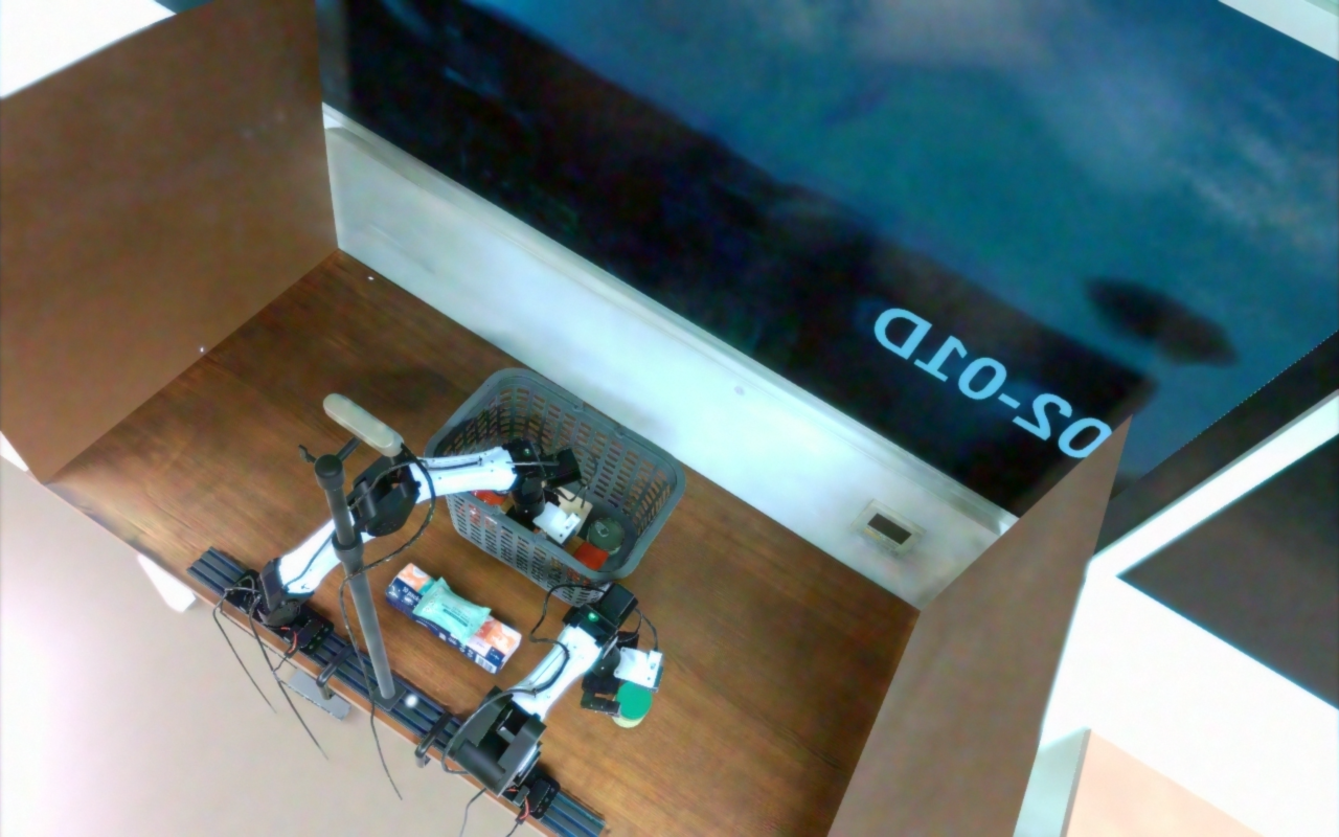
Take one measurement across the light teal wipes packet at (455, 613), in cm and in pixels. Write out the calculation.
Real size ≈ 12.0 cm
Edges: (425, 594), (478, 628)
Apparent size = sqrt((478 - 425)^2 + (628 - 594)^2) = 63 px
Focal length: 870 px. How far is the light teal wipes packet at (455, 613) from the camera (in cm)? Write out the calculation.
Distance from the camera = focal length * real size / apparent size = 870 * 12.0 / 63 = 165.7 cm
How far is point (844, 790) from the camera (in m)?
1.685
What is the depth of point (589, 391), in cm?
201.2
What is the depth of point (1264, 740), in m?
1.659
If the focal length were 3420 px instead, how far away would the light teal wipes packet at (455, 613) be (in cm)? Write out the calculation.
Distance from the camera = focal length * real size / apparent size = 3420 * 12.0 / 63 = 651.4 cm
